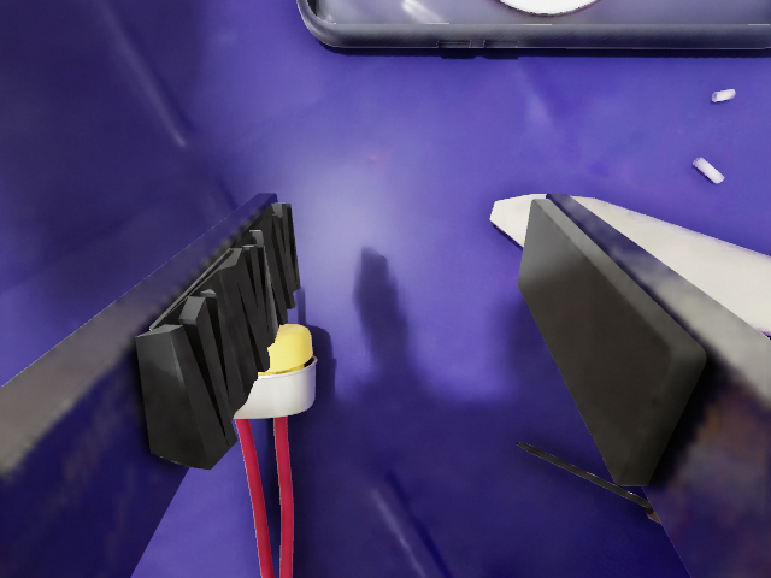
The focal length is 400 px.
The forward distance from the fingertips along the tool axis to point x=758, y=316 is 1 inch.
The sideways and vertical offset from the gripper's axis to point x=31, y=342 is 5 inches left and 2 inches down.
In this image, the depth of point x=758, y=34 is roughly 4 inches.
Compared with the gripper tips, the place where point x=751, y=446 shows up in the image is lower.
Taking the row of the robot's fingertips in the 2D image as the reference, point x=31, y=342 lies below it.
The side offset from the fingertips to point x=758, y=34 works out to 4 inches right.
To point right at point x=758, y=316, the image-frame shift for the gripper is down.
